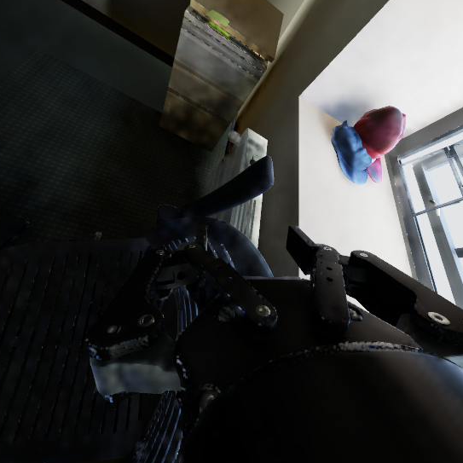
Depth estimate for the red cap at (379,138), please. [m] 0.639
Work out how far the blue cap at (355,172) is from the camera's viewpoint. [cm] 68.9
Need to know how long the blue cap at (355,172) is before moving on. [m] 0.235
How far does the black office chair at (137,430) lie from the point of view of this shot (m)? 0.445
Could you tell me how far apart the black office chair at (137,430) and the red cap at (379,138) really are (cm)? 104.8
